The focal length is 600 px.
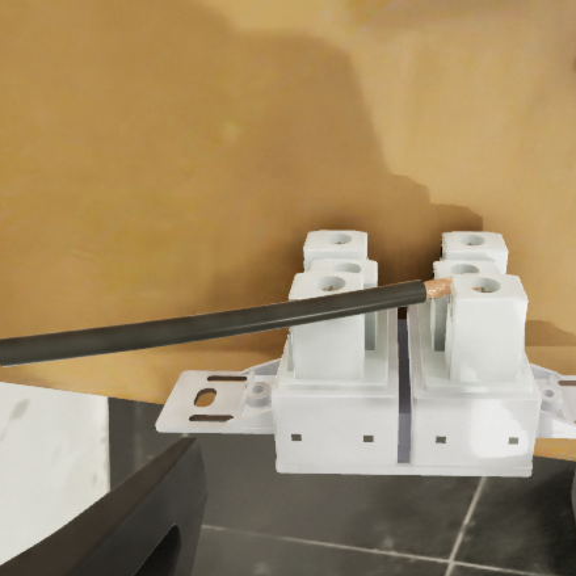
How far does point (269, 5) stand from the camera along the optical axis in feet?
0.358

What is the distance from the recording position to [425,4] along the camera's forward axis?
0.104m

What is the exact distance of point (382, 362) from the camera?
0.110 metres

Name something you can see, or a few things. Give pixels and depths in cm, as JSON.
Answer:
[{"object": "white socket module", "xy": [432, 378], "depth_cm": 10.4}, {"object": "short black wire", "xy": [138, 332], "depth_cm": 9.2}]

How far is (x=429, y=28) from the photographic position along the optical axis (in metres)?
0.106

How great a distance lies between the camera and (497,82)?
0.108 m

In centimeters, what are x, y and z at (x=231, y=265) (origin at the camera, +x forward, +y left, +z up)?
(13.6, 1.1, 0.5)

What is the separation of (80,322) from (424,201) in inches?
3.33

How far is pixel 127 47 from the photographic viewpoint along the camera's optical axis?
4.61 inches

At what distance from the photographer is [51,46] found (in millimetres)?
119

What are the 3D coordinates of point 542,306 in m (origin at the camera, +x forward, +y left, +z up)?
(0.129, -0.059, -0.004)

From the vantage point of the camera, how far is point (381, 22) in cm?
10.7
